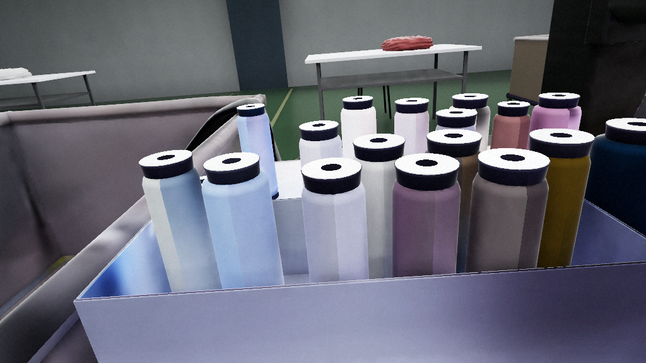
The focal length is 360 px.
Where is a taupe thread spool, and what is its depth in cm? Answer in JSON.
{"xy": [494, 196], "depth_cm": 15.6}
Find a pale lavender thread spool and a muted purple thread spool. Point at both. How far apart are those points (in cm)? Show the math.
Pale lavender thread spool: at (342, 237), depth ≈ 16.7 cm
Muted purple thread spool: at (423, 246), depth ≈ 16.4 cm
Difference in the image plane ≈ 3.7 cm
Depth difference = 16.7 − 16.4 = 0.3 cm
Straight-line distance = √(difference in the image plane² + depth difference²) = √(3.7² + 0.3²) = 3.7 cm
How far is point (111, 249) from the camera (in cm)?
22.4
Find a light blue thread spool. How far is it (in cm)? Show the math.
Pixel: (250, 238)
Opposite edges: (209, 226), (274, 216)
Span in the image = √((274 − 209)² + (226 − 216)²) = 66 px
True span ≈ 3.4 cm
Distance = focal length × true span ÷ span in the image = 360 × 3.4 ÷ 66 = 18.5 cm
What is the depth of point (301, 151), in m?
0.261
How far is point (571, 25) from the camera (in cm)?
85.6
